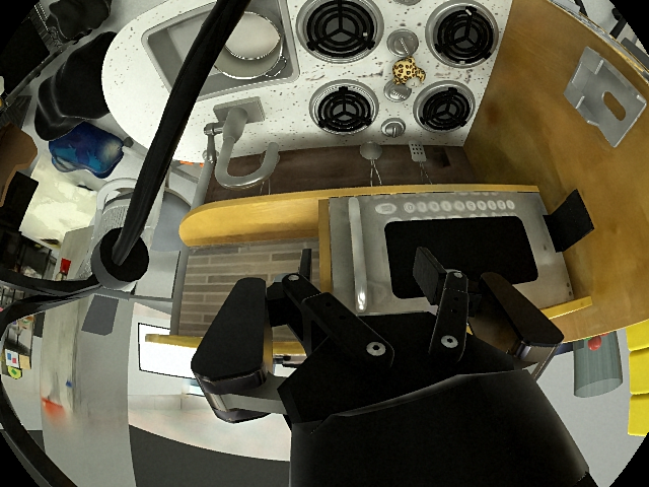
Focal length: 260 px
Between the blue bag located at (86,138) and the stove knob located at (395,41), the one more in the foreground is the stove knob.
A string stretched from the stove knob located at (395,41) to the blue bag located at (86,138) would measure 140.5 cm.
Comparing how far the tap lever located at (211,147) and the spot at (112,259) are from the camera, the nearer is the spot at (112,259).
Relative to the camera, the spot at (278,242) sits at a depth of 40.2 cm.
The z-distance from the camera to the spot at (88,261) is 66.0 cm.
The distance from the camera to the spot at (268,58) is 38.1 cm.
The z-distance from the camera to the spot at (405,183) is 48.2 cm.
